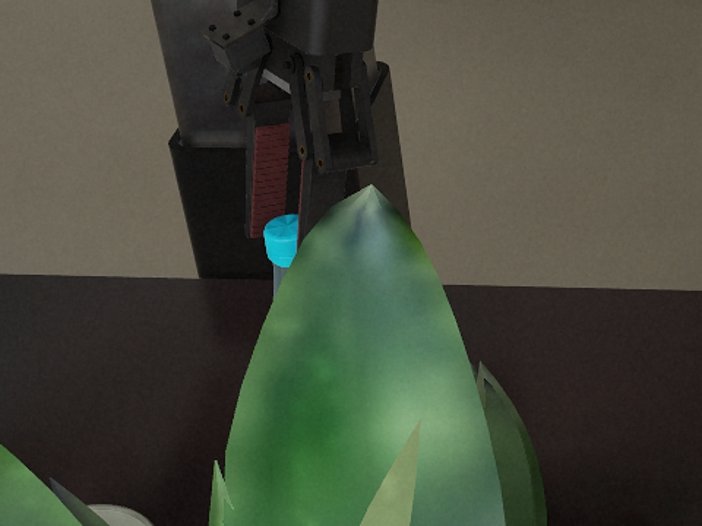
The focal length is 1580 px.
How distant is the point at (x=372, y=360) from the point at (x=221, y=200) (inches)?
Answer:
~37.6 inches
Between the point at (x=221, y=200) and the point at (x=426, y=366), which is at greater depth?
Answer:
Farther: the point at (x=221, y=200)
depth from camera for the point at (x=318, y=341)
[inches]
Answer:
Its depth is about 13.8 inches.
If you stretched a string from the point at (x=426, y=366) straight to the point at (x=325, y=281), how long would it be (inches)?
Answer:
About 1.2 inches apart.
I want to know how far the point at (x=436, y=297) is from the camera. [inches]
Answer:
Roughly 13.7 inches.
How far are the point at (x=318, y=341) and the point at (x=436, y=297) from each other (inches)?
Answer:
About 1.1 inches.
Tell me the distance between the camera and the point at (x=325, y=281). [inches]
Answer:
Its depth is about 14.0 inches.
